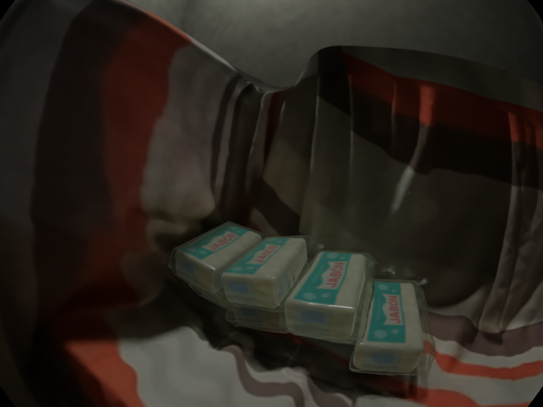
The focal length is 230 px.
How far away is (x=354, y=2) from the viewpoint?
73.4cm

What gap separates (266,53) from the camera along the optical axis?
983mm

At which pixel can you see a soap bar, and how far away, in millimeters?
(217, 242), 239 millimeters

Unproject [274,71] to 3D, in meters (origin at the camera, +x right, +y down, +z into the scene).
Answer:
(0.014, -0.653, 0.983)

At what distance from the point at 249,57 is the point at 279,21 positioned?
263 millimetres

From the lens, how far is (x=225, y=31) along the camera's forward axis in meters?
1.064

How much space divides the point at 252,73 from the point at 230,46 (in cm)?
26.8

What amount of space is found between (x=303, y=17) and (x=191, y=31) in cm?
81.6

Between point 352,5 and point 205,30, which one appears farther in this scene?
point 205,30

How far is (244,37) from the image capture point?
3.335 feet

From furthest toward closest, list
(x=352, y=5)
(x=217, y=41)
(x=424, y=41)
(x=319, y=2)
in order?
1. (x=217, y=41)
2. (x=319, y=2)
3. (x=352, y=5)
4. (x=424, y=41)

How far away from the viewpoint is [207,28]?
3.659 ft

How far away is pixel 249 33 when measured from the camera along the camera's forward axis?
3.287 ft

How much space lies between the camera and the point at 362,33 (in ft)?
2.508

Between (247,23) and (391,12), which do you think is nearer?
(391,12)

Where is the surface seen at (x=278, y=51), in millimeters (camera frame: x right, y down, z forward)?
(35, -765, 954)

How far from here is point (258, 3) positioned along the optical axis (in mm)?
941

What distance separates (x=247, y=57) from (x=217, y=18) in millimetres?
461
